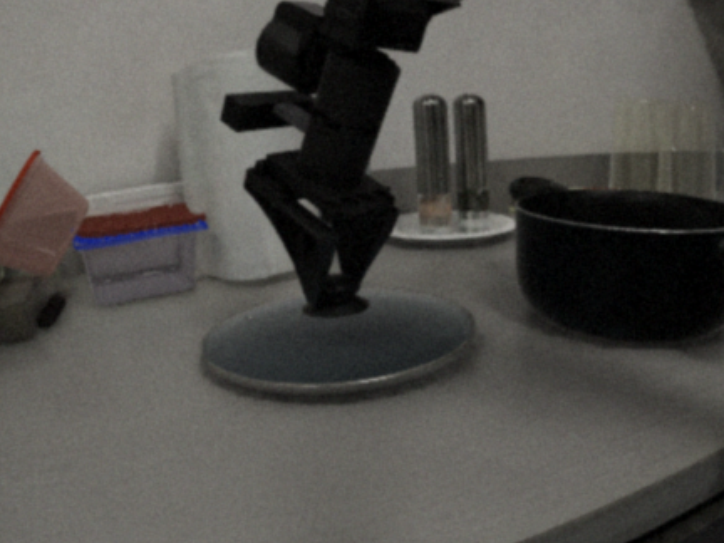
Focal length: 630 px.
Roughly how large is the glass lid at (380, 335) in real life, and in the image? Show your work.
Real size ≈ 23.9 cm
Opposite edges: (206, 335), (475, 335)
Size in pixels = 475 - 206 = 269 px
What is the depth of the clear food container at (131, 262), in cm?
77.6
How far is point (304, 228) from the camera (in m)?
0.48
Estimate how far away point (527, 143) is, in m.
1.12
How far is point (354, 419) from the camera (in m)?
0.43
